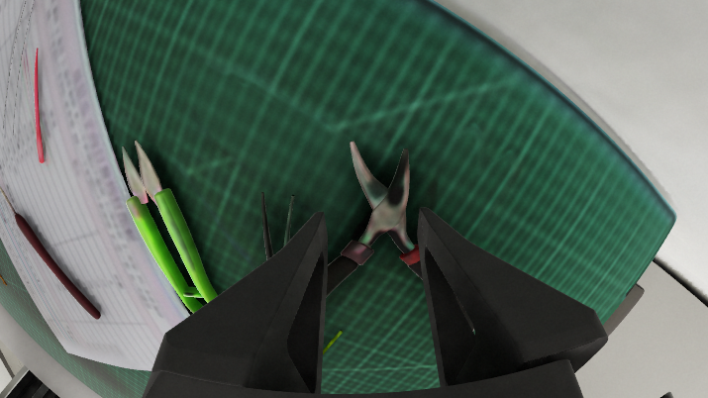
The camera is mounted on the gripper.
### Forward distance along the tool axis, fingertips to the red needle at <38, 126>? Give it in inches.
0.9 in

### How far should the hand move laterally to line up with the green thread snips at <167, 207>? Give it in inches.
left by 3.5 in

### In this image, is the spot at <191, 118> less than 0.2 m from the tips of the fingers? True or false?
true

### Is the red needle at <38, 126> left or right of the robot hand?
left

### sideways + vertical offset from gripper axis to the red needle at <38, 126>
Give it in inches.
left by 7.4 in; up by 1.6 in

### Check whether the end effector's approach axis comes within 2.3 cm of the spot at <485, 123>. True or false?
false

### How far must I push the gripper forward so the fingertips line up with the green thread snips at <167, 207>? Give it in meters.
0.005 m

